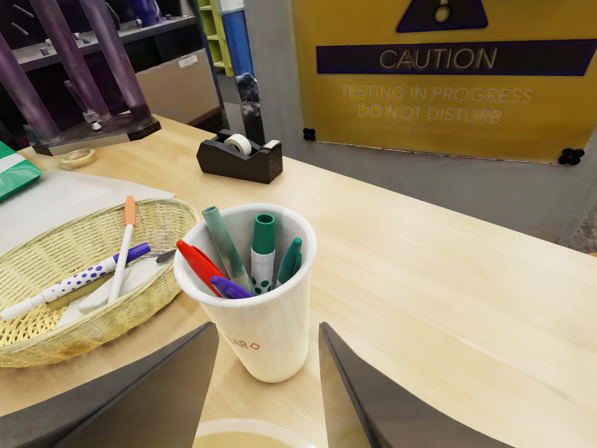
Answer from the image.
(1) Depth of the white stick near (x=118, y=275) from the viewer?
(A) 558 millimetres
(B) 948 millimetres
(C) 328 millimetres
Solution: (C) 328 millimetres
(2) depth from camera for the black tape dispenser near (x=249, y=160)
(A) 488 millimetres
(B) 218 millimetres
(C) 730 millimetres
(D) 326 millimetres
Solution: (A) 488 millimetres
(3) Where along the depth axis is the pale yellow wicker basket near (x=33, y=352), counting from the camera?
(A) 256 millimetres
(B) 363 millimetres
Solution: (A) 256 millimetres
(4) Which has more distance from the camera: the surface at (x=586, y=88) or the green cylinder near (x=234, y=260)?
(A) the surface at (x=586, y=88)
(B) the green cylinder near (x=234, y=260)
Solution: (A) the surface at (x=586, y=88)
(5) depth from camera for the surface at (x=503, y=283)
(A) 162 millimetres
(B) 321 millimetres
(C) 81 millimetres
Solution: (B) 321 millimetres
